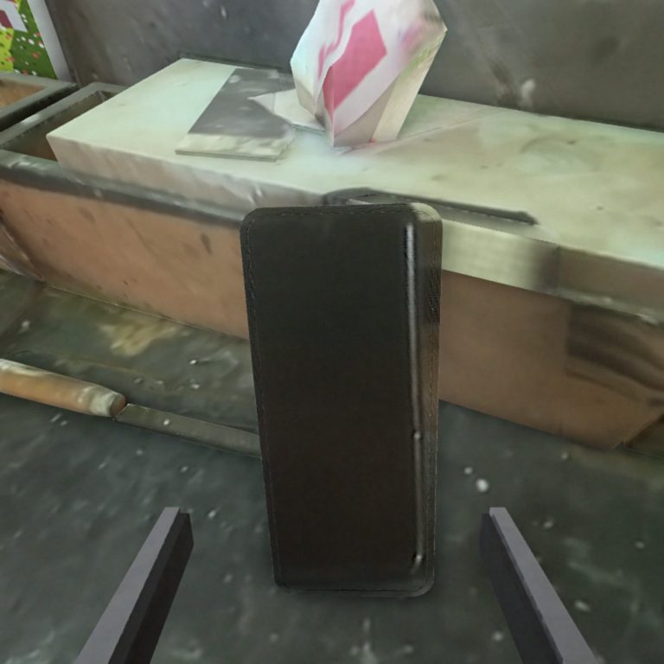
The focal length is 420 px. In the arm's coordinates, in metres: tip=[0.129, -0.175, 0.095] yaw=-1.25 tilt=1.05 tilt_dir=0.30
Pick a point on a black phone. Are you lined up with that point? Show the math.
Black phone: at (318, 296)
Spot straight below the gripper: (329, 584)
Gap right in the image: about -0.006 m
Gap up in the image: about 0.085 m
Image right, in the arm's axes = (cos(yaw), sin(yaw)) = (cos(-1.25), sin(-1.25)) = (0.315, -0.949)
Image up, in the arm's axes = (-sin(yaw), cos(yaw)) = (0.949, 0.315)
Move = gap right * image right + gap up * image up = -0.006 * (0.315, -0.949) + 0.085 * (0.949, 0.315) = (0.079, 0.032) m
Goal = tip + move = (0.129, -0.175) + (0.079, 0.032) = (0.208, -0.143) m
Distance to move = sqrt(0.079^2 + 0.032^2) = 0.085 m
Lined up (within 0.02 m)? 0.085 >= 0.02, so no
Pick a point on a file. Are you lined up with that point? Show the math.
File: at (72, 398)
Spot straight below the gripper: (329, 584)
Gap right in the image: about -0.147 m
Gap up in the image: about 0.091 m
Image right, in the arm's axes = (cos(yaw), sin(yaw)) = (cos(-1.25), sin(-1.25)) = (0.315, -0.949)
Image up, in the arm's axes = (-sin(yaw), cos(yaw)) = (0.949, 0.315)
Move = gap right * image right + gap up * image up = -0.147 * (0.315, -0.949) + 0.091 * (0.949, 0.315) = (0.040, 0.168) m
Goal = tip + move = (0.129, -0.175) + (0.040, 0.168) = (0.169, -0.007) m
Distance to move = sqrt(0.040^2 + 0.168^2) = 0.173 m
Lined up (within 0.02 m)? 0.173 >= 0.02, so no
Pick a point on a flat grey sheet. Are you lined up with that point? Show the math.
Flat grey sheet: at (235, 118)
Spot straight below the gripper: (329, 584)
Gap right in the image: about -0.051 m
Gap up in the image: about 0.190 m
Image right, in the arm's axes = (cos(yaw), sin(yaw)) = (cos(-1.25), sin(-1.25)) = (0.315, -0.949)
Image up, in the arm's axes = (-sin(yaw), cos(yaw)) = (0.949, 0.315)
Move = gap right * image right + gap up * image up = -0.051 * (0.315, -0.949) + 0.190 * (0.949, 0.315) = (0.164, 0.108) m
Goal = tip + move = (0.129, -0.175) + (0.164, 0.108) = (0.293, -0.067) m
Distance to move = sqrt(0.164^2 + 0.108^2) = 0.196 m
Lined up (within 0.02 m)? 0.196 >= 0.02, so no
